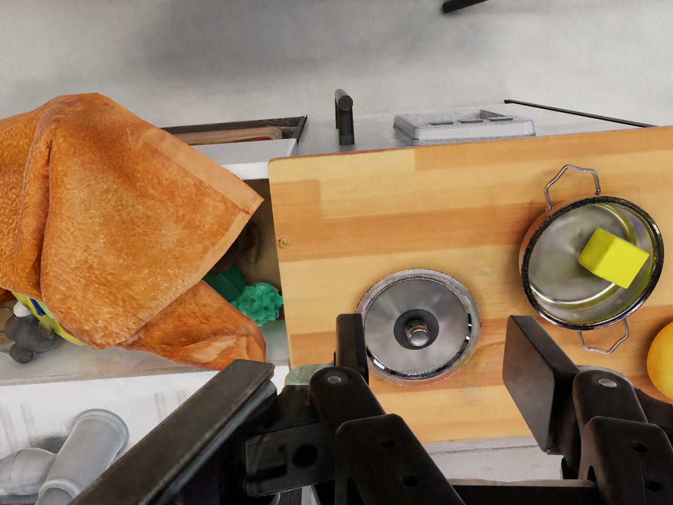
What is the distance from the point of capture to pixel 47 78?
92.3 cm

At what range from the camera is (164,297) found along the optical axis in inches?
15.91

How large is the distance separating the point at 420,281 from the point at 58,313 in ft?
0.867

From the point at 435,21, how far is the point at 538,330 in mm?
859

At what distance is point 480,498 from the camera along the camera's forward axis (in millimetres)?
88

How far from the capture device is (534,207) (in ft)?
1.354

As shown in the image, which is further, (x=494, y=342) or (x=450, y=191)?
(x=494, y=342)

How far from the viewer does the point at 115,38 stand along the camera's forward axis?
2.971 feet

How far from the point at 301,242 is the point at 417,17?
2.071 ft

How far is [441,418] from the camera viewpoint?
468 millimetres

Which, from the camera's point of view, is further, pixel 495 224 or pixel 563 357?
pixel 495 224

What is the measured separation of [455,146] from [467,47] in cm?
59.8

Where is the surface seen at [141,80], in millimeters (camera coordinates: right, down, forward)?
(-321, -283, 927)

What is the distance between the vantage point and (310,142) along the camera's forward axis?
594 millimetres

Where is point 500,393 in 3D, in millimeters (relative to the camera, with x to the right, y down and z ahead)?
(135, 116, 462)

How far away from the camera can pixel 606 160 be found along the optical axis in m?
0.403

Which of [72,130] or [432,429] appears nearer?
[72,130]
